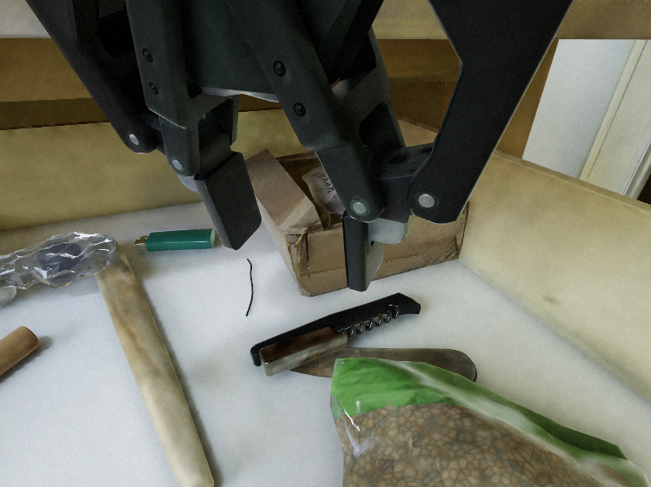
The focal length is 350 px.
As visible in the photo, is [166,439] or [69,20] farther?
[166,439]

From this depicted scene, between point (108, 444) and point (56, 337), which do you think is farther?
point (56, 337)

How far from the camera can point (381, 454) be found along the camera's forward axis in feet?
0.41

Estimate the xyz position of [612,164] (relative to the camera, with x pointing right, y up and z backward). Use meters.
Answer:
(1.072, 0.291, -1.302)

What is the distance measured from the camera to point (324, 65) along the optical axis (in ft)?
0.27

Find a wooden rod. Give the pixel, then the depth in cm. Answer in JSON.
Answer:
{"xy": [165, 411], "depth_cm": 16.6}

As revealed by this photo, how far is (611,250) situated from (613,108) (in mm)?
1468

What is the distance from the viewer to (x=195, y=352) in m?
0.22

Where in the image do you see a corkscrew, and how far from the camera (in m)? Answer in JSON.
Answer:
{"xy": [312, 335], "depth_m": 0.211}

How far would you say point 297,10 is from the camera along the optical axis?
7.0 cm

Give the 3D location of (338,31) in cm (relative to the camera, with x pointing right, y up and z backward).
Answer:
(0.3, 4.4, -7.4)

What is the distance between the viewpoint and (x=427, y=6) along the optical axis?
0.19m

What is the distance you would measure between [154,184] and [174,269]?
0.14 metres

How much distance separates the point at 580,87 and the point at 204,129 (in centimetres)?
174.9

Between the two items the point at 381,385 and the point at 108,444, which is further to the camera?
the point at 108,444

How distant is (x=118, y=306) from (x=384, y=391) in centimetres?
18.9

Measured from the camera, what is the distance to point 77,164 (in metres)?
0.35

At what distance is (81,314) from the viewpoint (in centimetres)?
24.5

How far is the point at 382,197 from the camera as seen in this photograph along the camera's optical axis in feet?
0.31
